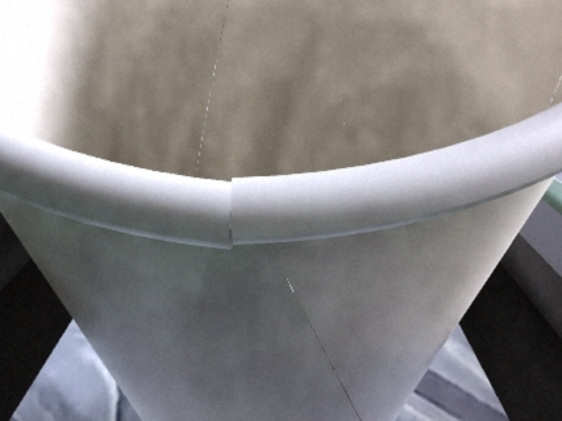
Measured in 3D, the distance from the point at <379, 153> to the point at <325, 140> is 1.1 centimeters.
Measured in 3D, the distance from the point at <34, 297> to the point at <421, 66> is 6.4 centimeters.
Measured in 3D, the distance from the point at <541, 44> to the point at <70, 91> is 5.9 centimeters.
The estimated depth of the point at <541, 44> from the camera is 6.6 centimeters.
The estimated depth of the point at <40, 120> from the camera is 7.5 centimeters.
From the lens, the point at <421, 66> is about 8.9 centimeters away.
